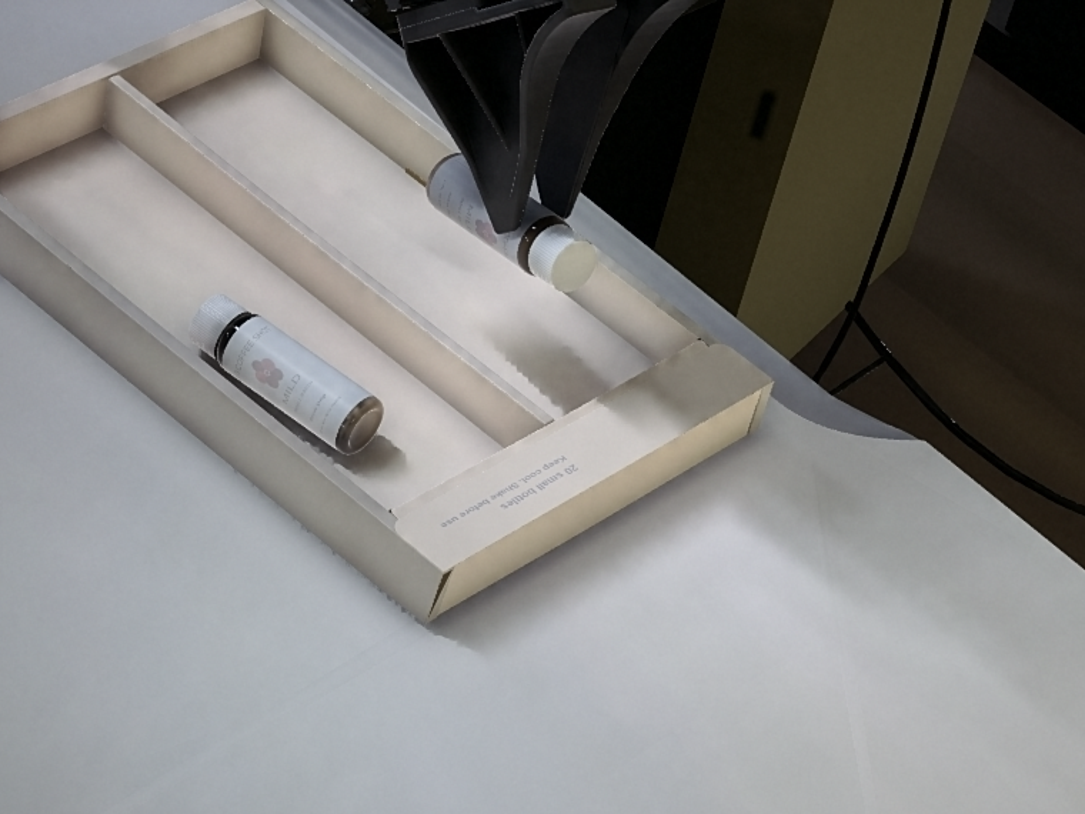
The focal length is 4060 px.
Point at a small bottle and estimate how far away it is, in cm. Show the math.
Pixel: (270, 349)
Opposite edges: (225, 330), (373, 435)
Apparent size = sqrt((373 - 225)^2 + (435 - 330)^2) = 181 px
Physical size: about 6.6 cm
Depth = focal length * physical size / apparent size = 4060 * 6.6 / 181 = 148.0 cm
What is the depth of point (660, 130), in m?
2.520
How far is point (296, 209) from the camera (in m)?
1.576
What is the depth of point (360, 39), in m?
1.675
